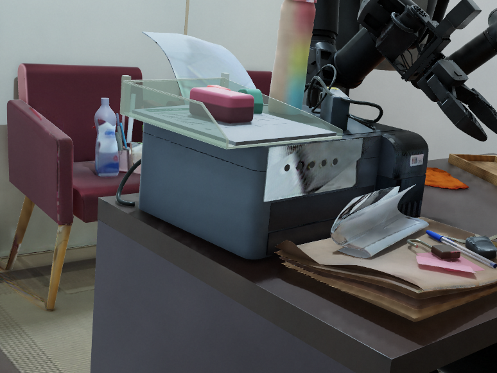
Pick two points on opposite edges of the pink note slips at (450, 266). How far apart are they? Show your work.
Physical size ≈ 8.2 cm
Endpoints: (416, 259), (474, 271)
Apparent size = √((474 − 416)² + (271 − 259)²) = 59 px
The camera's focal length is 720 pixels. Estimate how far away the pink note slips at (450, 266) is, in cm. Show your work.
Depth = focal length × physical size ÷ apparent size = 720 × 8.2 ÷ 59 = 100.1 cm
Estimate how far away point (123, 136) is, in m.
2.74
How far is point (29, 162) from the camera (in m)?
2.60
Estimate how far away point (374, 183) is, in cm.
125.1
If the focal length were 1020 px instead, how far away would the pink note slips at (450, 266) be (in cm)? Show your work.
Depth = focal length × physical size ÷ apparent size = 1020 × 8.2 ÷ 59 = 141.8 cm
